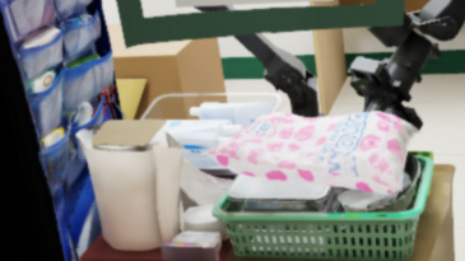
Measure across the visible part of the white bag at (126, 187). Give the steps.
Real size: about 14.3 cm
Endpoints: (93, 188), (180, 186)
Size in pixels = sqrt((180 - 93)^2 + (188 - 186)^2) = 87 px
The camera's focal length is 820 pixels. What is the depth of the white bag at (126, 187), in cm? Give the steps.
Distance from the camera = focal length * real size / size in pixels = 820 * 14.3 / 87 = 134.8 cm
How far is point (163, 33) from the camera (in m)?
1.12
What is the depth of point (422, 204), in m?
1.16
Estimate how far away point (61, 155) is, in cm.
129.7
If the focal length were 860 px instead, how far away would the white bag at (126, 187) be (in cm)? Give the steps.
Distance from the camera = focal length * real size / size in pixels = 860 * 14.3 / 87 = 141.4 cm
